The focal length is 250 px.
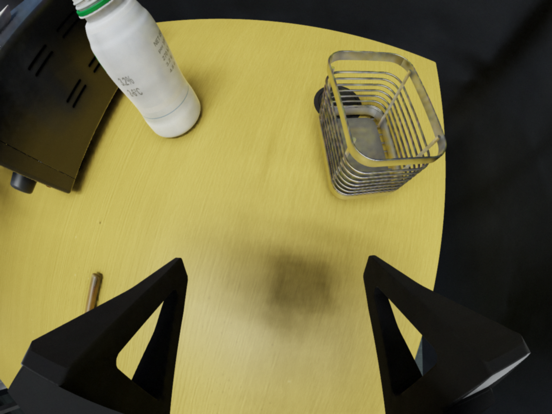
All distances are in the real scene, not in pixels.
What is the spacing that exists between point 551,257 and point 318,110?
610mm

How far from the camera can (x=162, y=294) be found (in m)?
0.083

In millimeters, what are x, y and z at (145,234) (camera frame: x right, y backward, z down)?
(-142, -244, 30)

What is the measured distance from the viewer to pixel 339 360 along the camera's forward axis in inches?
8.11

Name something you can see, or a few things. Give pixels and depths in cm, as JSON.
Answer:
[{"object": "wooden-handled spoon", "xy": [92, 293], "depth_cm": 21.9}, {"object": "wire basket", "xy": [350, 156], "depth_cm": 24.6}, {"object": "white plastic bottle", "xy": [118, 29], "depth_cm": 12.1}]

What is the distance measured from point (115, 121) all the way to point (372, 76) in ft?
1.173

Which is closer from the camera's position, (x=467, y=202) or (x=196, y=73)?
(x=196, y=73)

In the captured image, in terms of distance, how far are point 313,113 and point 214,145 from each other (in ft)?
0.388

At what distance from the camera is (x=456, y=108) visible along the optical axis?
648 millimetres

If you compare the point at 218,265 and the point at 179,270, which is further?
the point at 218,265

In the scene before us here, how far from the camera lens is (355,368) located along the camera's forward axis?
203 mm

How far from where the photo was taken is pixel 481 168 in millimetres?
598

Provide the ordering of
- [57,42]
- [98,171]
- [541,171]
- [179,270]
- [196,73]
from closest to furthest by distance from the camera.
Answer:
1. [179,270]
2. [57,42]
3. [98,171]
4. [196,73]
5. [541,171]

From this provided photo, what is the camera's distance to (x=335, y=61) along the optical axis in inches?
11.37

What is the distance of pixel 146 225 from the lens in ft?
0.809

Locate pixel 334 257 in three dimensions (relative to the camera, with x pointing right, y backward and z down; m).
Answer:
(0.056, -0.231, 0.049)

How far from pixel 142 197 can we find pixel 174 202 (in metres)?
0.044

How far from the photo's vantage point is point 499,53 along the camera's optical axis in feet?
1.171
